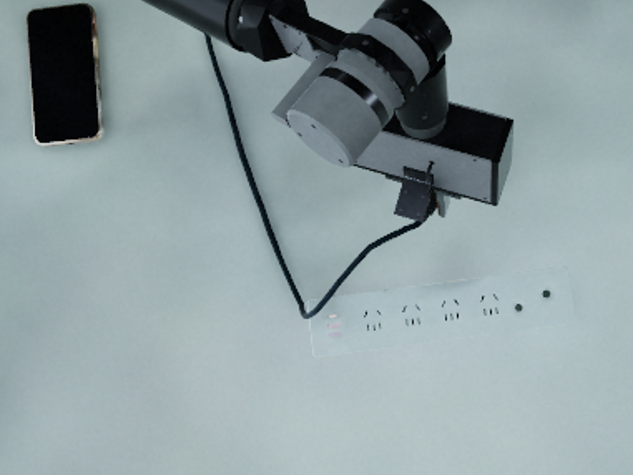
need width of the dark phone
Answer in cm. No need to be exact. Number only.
8
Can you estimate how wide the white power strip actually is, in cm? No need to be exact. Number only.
6
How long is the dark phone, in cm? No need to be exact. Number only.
15
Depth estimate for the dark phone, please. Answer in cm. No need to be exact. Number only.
105
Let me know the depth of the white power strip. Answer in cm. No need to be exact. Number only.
103
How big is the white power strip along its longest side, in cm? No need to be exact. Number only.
28
